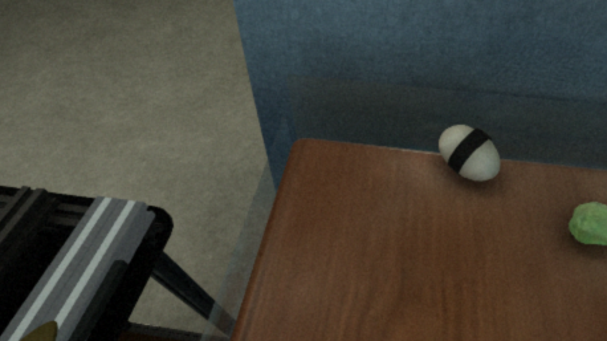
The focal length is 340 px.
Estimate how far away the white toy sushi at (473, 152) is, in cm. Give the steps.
True size ≈ 4.3 cm
Edge pixels: (440, 152), (496, 152)
Size in the image = 496 − 440 = 56 px
Distance = focal length × true size ÷ size in the image = 340 × 4.3 ÷ 56 = 26.1 cm
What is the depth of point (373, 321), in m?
0.22
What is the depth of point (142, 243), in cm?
27.3
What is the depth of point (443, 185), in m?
0.29
